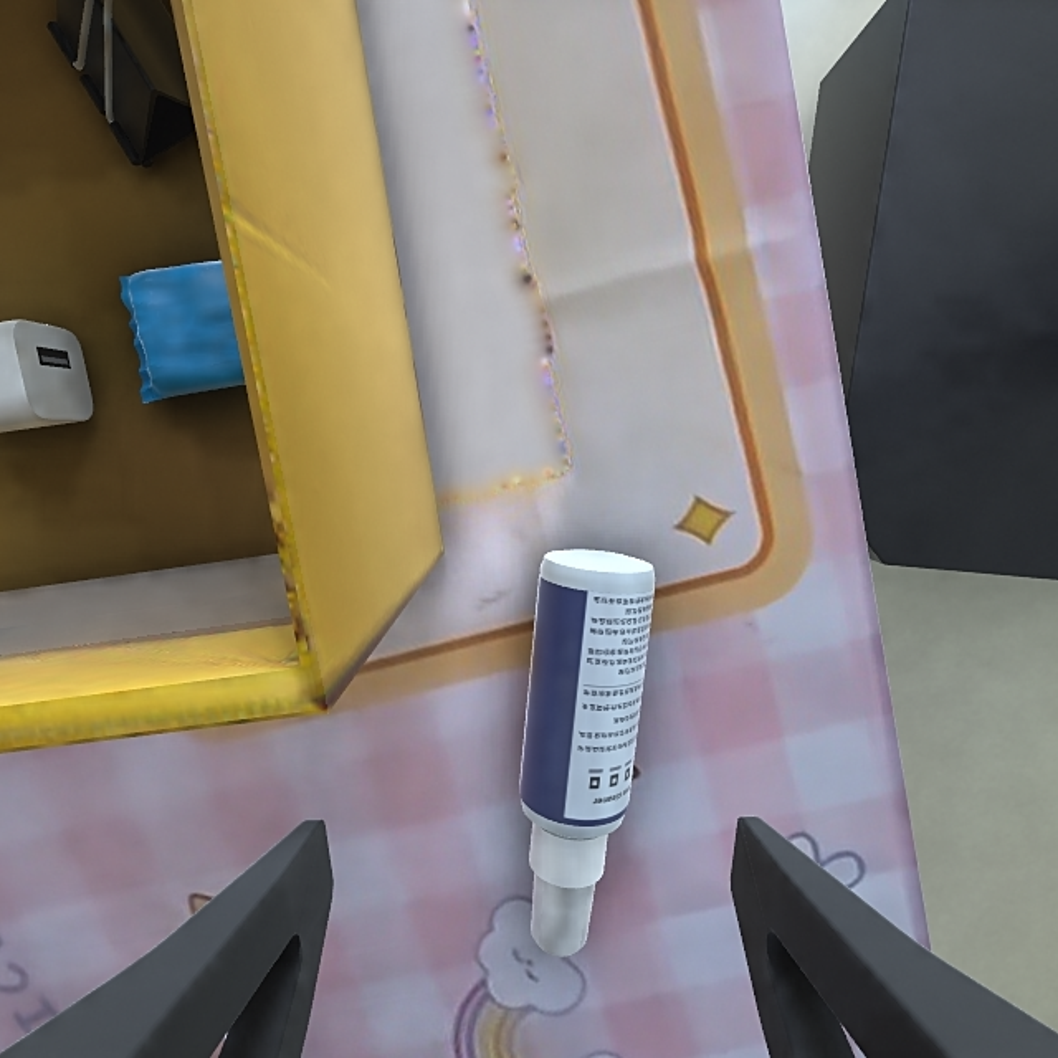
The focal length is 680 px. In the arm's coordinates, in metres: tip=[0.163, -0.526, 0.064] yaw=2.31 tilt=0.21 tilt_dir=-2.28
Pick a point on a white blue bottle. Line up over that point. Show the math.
White blue bottle: at (564, 683)
Spot straight below the gripper: (535, 662)
Gap right in the picture ≈ 0.007 m
Gap up in the picture ≈ -0.002 m
Picture right, in the arm's axes = (cos(yaw), sin(yaw)) = (cos(2.31), sin(2.31)) = (-0.674, 0.739)
Picture up, in the arm's axes = (-sin(yaw), cos(yaw)) = (-0.739, -0.674)
Move = gap right × picture right + gap up × picture up = 0.007 × (-0.674, 0.739) + (-0.002) × (-0.739, -0.674) = (-0.003, 0.007) m
Target = tip + move = (0.163, -0.526) + (-0.003, 0.007) = (0.160, -0.519) m
Length of the move = √((-0.003)² + 0.007²) = 0.008 m
Lined up to begin with (within 0.02 m)? 0.008 < 0.02, so yes
